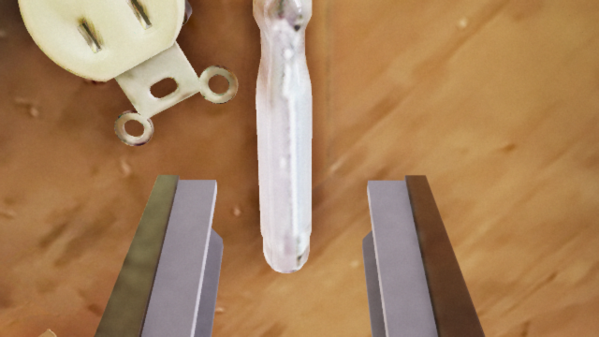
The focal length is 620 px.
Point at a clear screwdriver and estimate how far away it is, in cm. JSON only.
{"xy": [291, 114], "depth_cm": 14.9}
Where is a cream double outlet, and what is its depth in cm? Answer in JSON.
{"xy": [86, 47], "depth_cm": 13.7}
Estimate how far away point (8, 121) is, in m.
0.163
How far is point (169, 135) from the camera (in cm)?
16.5
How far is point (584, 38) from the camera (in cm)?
15.2
